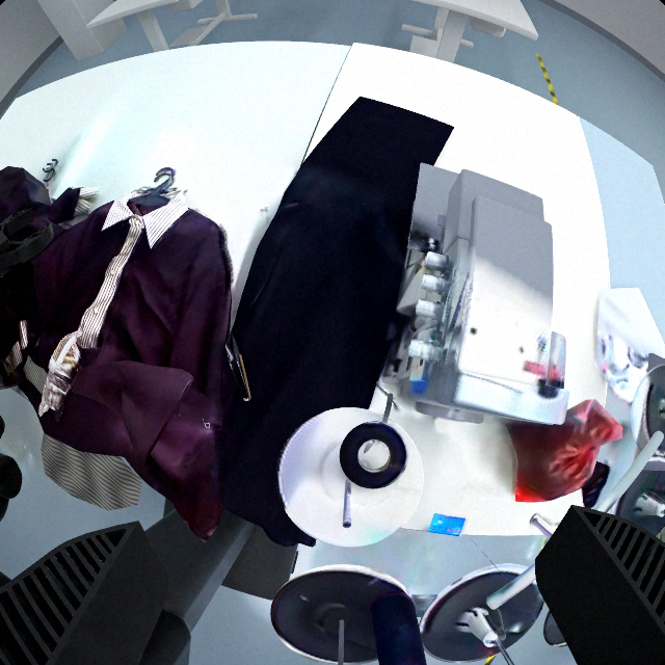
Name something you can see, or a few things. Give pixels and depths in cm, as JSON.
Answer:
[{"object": "dark thread spool", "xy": [396, 629], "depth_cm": 15.7}, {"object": "thread stand", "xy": [469, 633], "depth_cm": 19.1}, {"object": "red plastic bag", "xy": [548, 478], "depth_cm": 40.5}, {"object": "dark maroon garment", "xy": [157, 386], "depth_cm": 39.2}, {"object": "sewing machine", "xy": [464, 334], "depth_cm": 30.7}, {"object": "black cloth", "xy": [345, 253], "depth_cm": 52.1}]

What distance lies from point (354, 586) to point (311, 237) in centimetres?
49.8

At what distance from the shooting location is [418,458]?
0.38 metres

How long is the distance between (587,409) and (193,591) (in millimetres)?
693

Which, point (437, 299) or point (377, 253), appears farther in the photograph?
point (377, 253)

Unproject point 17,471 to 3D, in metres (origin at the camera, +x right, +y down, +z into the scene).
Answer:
(-0.542, 0.239, 0.323)

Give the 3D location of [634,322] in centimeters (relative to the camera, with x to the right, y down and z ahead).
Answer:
(65.0, -2.1, 47.5)

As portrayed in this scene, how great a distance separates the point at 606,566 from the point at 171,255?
63.4 centimetres

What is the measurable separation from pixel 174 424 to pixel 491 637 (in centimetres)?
51.0

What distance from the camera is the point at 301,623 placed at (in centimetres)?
20.5

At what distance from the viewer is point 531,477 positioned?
1.409ft

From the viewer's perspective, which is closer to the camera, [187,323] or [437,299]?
[437,299]

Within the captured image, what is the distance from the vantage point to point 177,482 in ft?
1.52

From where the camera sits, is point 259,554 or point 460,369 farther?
point 259,554

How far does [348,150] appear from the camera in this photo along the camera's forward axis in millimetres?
569

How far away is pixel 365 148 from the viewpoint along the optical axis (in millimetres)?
566

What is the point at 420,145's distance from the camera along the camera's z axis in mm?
569

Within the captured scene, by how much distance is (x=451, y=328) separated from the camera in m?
0.30
